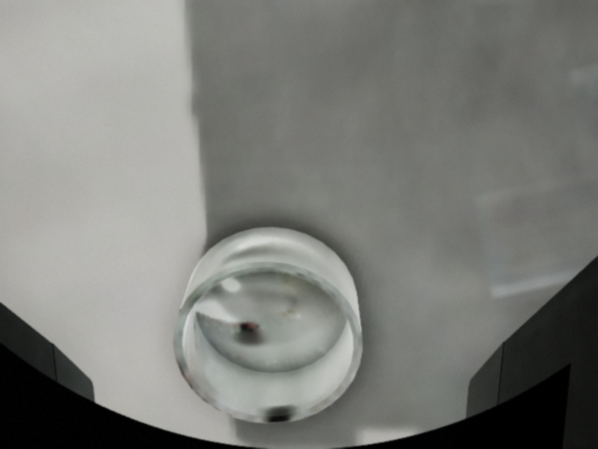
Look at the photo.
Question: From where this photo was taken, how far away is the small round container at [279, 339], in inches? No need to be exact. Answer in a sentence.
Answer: In camera coordinates, the small round container at [279, 339] has a depth of 5in.

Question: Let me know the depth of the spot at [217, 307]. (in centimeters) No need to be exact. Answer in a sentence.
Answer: The spot at [217, 307] is at a depth of 13cm.

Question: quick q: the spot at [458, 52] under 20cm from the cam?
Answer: Yes

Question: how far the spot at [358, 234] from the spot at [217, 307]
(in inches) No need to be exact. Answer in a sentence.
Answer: The spot at [358, 234] and the spot at [217, 307] are 1in apart.

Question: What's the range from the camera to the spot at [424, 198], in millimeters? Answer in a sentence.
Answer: Relative to the camera, the spot at [424, 198] sits at a depth of 122mm.

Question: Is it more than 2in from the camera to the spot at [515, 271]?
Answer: Yes

